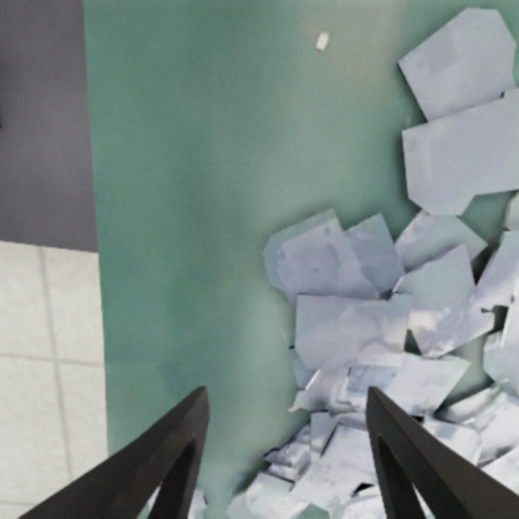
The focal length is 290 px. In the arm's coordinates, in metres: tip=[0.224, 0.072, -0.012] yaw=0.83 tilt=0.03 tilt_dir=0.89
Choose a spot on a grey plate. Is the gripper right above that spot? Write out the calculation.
Grey plate: pixel (452, 181)
Going straight down, the gripper lands at: (285, 334)
Offset right in the image ≈ 0.067 m
Offset up in the image ≈ 0.073 m
Image right, in the arm's axes = (cos(yaw), sin(yaw)) = (cos(0.83), sin(0.83)) = (0.675, 0.738)
Image up, in the arm's axes = (-sin(yaw), cos(yaw)) = (-0.738, 0.675)
Move = offset right × image right + offset up × image up = 0.067 × (0.675, 0.738) + 0.073 × (-0.738, 0.675) = (-0.009, 0.099) m
New position = tip + move = (0.224, 0.072) + (-0.009, 0.099) = (0.215, 0.171) m
Distance to move = √((-0.009)² + 0.099²) = 0.099 m
Lined up (within 0.02 m)? 0.099 ≥ 0.02, so no
